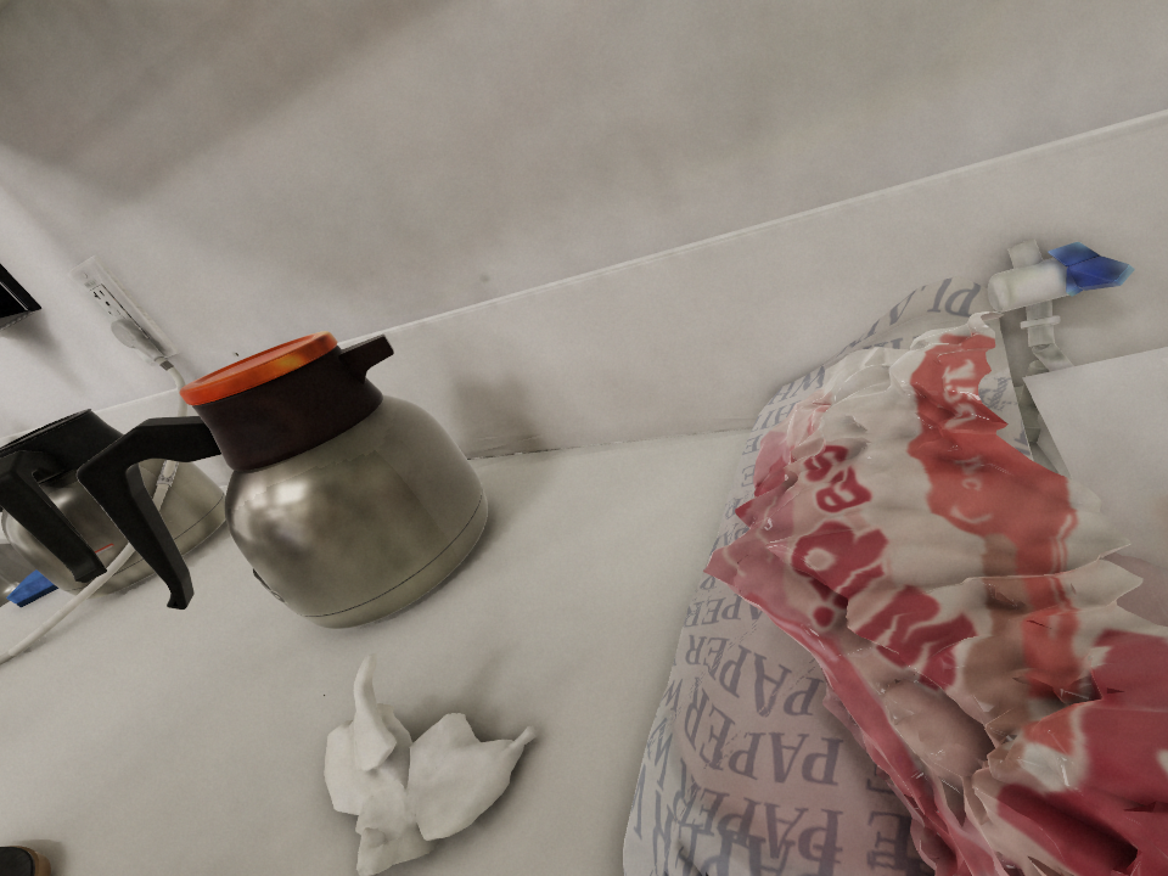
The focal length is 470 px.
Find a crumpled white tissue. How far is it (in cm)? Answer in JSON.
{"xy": [453, 780], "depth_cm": 20.3}
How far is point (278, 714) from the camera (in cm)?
28.9
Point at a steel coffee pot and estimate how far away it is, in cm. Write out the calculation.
Pixel: (326, 497)
Endpoints: (225, 397), (372, 621)
Span in the image = √((372 − 225)² + (621 − 397)²) = 268 px
Real span ≈ 16.9 cm
Depth = focal length × real span ÷ span in the image = 470 × 16.9 ÷ 268 = 29.6 cm
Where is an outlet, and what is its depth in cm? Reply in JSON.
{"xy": [104, 298], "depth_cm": 54.9}
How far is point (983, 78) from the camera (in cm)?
25.1
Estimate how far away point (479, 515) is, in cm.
37.5
